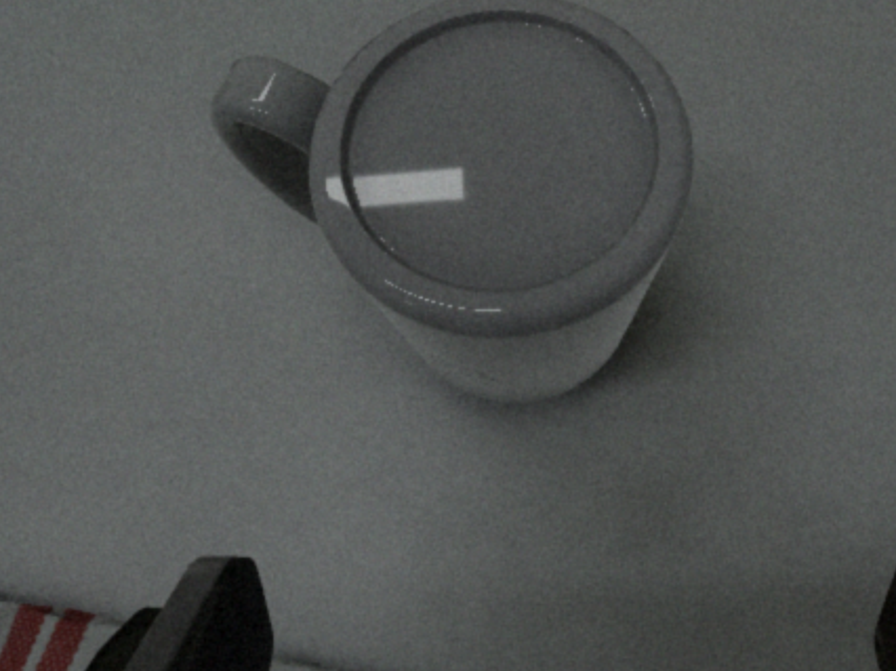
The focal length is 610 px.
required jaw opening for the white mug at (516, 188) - 79mm
